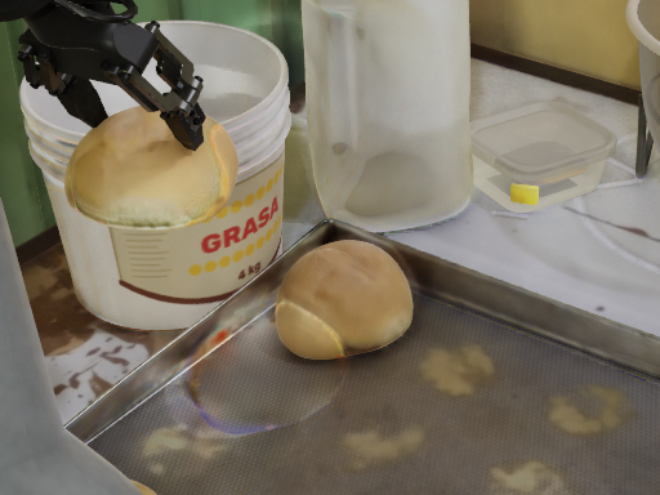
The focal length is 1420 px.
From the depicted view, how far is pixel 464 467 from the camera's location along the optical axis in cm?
99.8

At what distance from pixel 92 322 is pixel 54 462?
2.655ft

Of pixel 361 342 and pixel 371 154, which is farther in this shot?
pixel 371 154

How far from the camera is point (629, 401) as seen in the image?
3.439 ft

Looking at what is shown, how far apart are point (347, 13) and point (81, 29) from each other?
370 mm

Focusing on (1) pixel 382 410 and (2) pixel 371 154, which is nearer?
(1) pixel 382 410

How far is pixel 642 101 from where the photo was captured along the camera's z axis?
123.4cm

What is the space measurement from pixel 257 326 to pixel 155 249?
11.0 cm

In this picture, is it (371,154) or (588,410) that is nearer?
(588,410)

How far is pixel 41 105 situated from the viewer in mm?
1157

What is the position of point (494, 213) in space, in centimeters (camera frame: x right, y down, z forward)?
(14.8, -3.1, 127.8)

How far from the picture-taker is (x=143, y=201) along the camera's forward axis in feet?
3.003

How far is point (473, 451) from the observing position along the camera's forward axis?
1011 mm

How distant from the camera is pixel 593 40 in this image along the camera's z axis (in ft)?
4.895

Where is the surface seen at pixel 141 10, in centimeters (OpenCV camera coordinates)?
(-26.9, -33.7, 201.7)

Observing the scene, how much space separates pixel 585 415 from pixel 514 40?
62.8 centimetres

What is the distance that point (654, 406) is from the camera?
3.419ft
